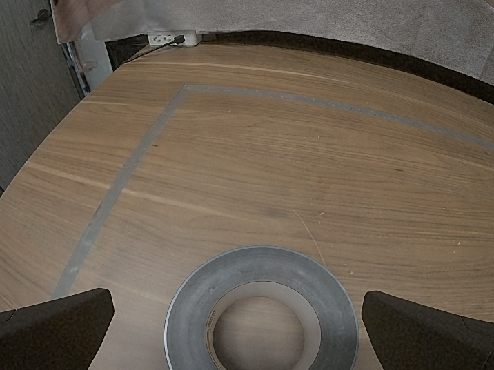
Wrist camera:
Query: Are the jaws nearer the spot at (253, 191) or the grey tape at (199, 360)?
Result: The grey tape at (199, 360)
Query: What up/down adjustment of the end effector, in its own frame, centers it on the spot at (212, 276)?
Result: Down: 0.04 meters
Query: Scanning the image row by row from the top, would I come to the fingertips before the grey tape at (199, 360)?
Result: Yes
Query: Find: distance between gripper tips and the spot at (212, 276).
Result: 0.11 meters
